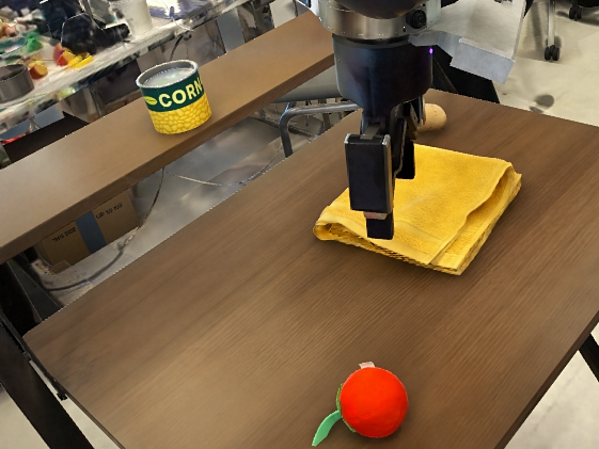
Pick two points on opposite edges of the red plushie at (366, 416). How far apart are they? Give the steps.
True size: about 4.9 cm
Opposite edges: (336, 401), (394, 430)
Apparent size = sqrt((394 - 336)^2 + (430 - 401)^2) = 65 px
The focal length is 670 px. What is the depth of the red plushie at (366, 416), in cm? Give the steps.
Depth = focal length * true size / apparent size = 670 * 4.9 / 65 = 50.5 cm
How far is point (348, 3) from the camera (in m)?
0.339
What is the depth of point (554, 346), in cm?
55.6
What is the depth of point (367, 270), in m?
0.673
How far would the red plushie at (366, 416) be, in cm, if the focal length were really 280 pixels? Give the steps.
Depth = focal length * true size / apparent size = 280 * 4.9 / 65 = 21.1 cm
